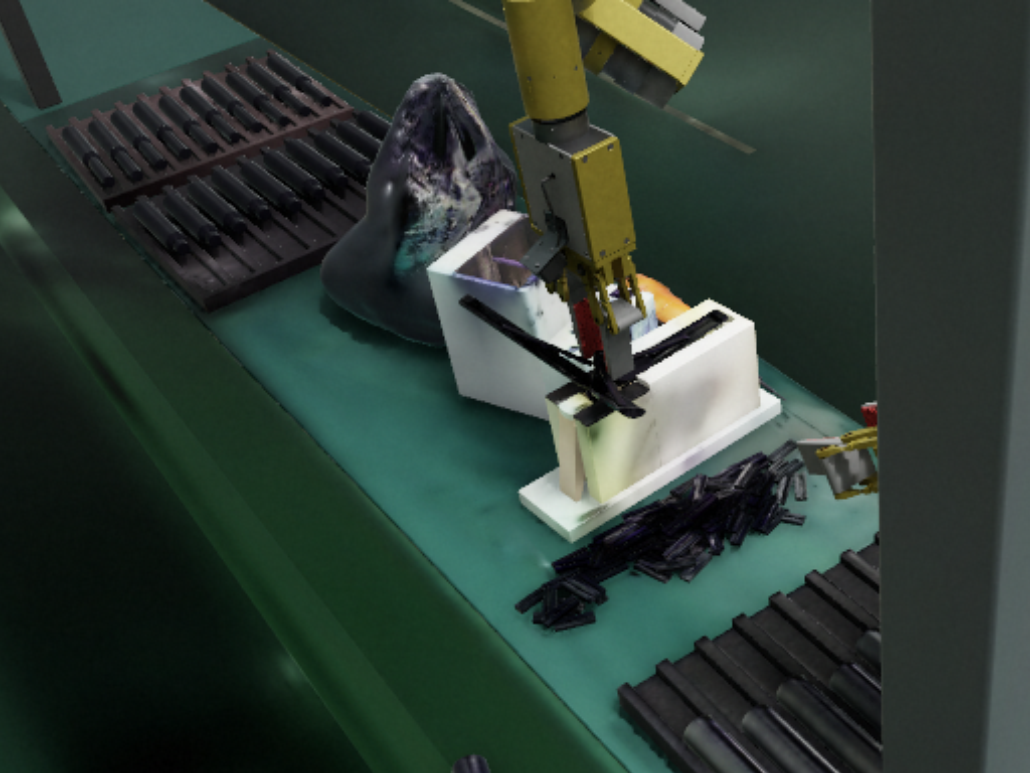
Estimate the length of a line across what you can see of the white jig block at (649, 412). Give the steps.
Physical span ≈ 25.0 cm
Edge pixels: (519, 494), (756, 346)
Apparent span = √((756 - 519)² + (494 - 346)²) = 279 px
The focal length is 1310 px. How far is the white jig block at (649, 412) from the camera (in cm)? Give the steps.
Depth = focal length · physical span / apparent span = 1310 · 25.0 / 279 = 117.4 cm
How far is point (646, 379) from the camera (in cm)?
111.5
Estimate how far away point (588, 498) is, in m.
1.15
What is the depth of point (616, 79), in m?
1.18
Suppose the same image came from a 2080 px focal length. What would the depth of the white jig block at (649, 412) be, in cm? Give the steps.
Depth = focal length · physical span / apparent span = 2080 · 25.0 / 279 = 186.4 cm
